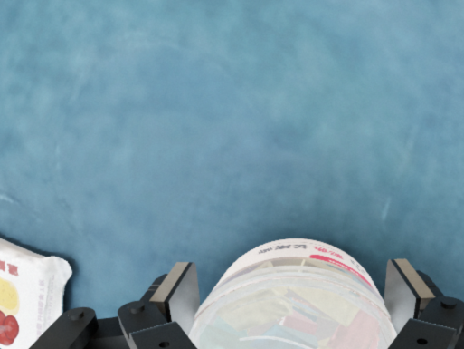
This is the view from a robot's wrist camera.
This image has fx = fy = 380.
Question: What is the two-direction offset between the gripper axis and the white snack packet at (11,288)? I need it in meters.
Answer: Left by 0.179 m, down by 0.031 m.

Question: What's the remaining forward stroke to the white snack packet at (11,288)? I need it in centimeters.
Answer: Roughly 3.6 cm.

